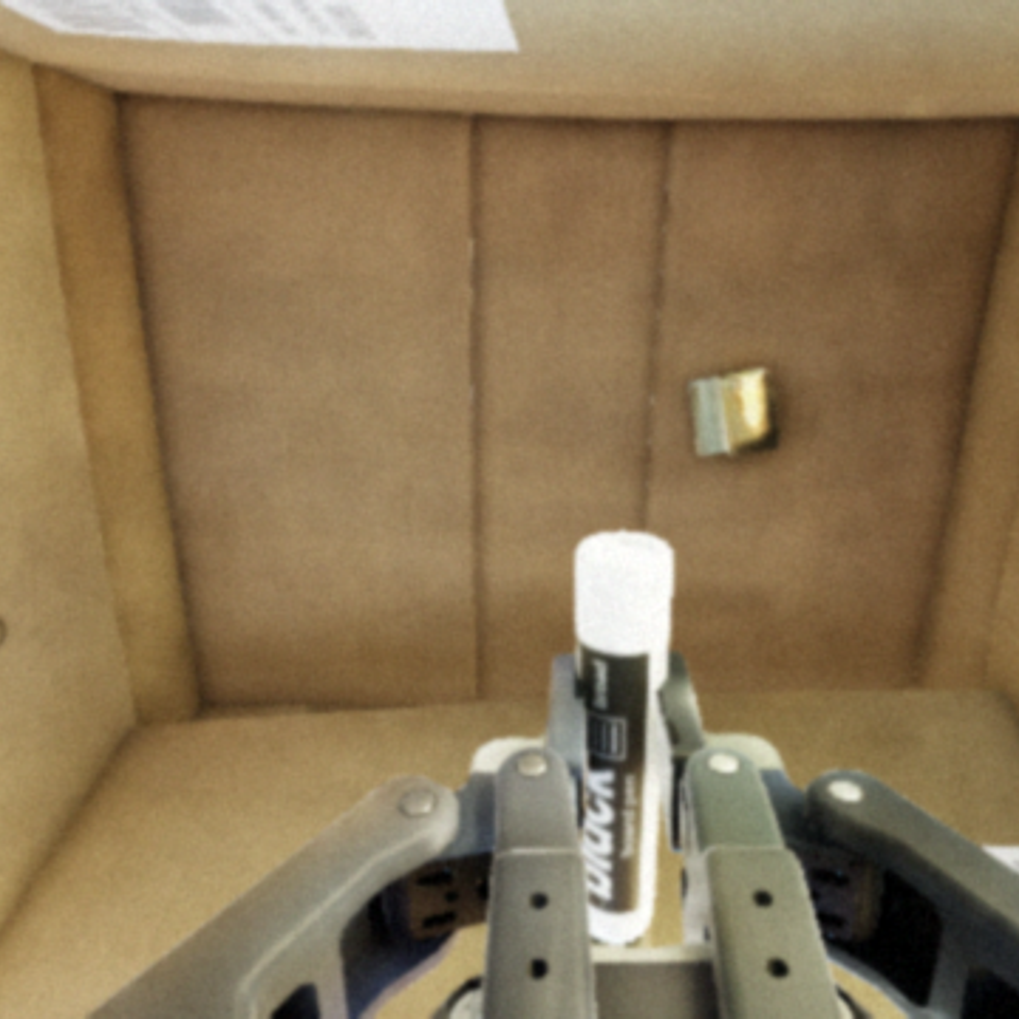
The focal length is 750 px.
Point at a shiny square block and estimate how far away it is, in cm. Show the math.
Pixel: (743, 428)
Edge pixels: (693, 418), (775, 408)
Apparent size = √((775 − 693)² + (418 − 408)²) = 83 px
Actual size ≈ 4.4 cm
Distance = focal length × actual size ÷ apparent size = 750 × 4.4 ÷ 83 = 39.8 cm
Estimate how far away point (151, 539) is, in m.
0.416
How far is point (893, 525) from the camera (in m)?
0.445
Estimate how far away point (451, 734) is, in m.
0.359
